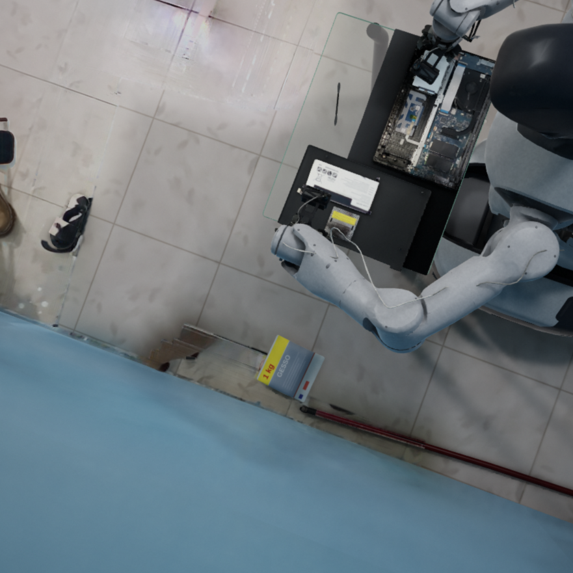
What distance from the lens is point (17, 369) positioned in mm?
2047

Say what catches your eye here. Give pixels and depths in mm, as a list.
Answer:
- perforated metal shield (346, 222): 2000 mm
- black sandal (60, 237): 2804 mm
- black desk mat (391, 73): 2006 mm
- opened laptop internals (453, 159): 1969 mm
- white laptop battery (330, 180): 2005 mm
- laptop wide ribbon cable (445, 105): 1971 mm

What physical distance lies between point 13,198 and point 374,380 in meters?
1.605

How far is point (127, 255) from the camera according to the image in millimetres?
2839

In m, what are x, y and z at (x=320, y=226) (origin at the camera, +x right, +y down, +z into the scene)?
(0.096, -0.167, 2.010)

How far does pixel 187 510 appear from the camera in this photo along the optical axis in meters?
1.418

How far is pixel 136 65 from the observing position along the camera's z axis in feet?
9.381

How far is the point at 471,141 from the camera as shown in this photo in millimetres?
1961

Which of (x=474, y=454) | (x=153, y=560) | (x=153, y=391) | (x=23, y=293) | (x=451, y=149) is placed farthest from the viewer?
(x=23, y=293)

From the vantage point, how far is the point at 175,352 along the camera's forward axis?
2.808m

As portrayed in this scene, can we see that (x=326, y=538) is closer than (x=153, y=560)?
No

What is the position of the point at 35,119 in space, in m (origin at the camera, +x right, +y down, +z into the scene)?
(-1.013, -0.672, 2.893)

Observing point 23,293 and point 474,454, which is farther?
point 23,293

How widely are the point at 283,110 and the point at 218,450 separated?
1.424 m

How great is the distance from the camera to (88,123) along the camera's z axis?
2871 mm

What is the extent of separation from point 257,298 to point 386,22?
1.180m

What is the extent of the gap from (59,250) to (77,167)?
1.107ft

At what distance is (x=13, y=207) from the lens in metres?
2.890
